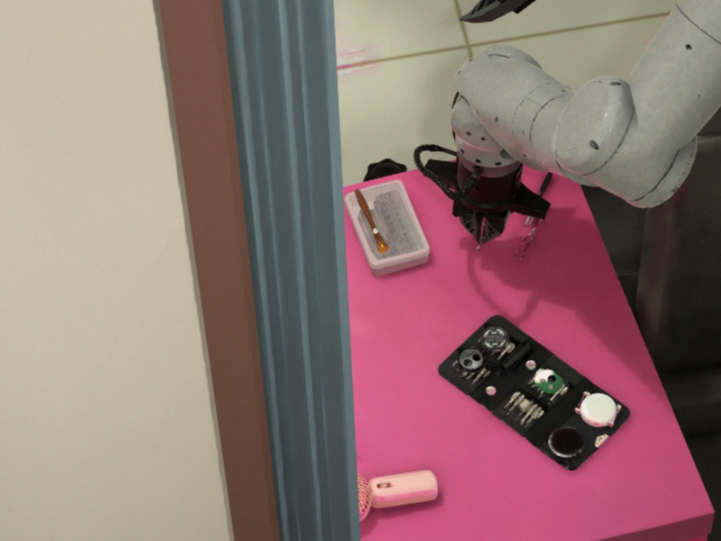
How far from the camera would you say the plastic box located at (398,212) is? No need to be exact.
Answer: The plastic box located at (398,212) sits about 3.0 m away.
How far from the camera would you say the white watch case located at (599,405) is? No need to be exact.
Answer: The white watch case located at (599,405) sits about 2.8 m away.
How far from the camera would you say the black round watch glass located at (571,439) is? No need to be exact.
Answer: The black round watch glass located at (571,439) sits about 2.8 m away.
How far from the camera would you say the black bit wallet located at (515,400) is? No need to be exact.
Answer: The black bit wallet located at (515,400) sits about 2.9 m away.
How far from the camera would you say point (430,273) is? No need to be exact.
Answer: Point (430,273) sits about 3.0 m away.
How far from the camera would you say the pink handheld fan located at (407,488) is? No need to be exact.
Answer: The pink handheld fan located at (407,488) sits about 2.8 m away.
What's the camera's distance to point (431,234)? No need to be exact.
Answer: Roughly 3.0 m from the viewpoint.
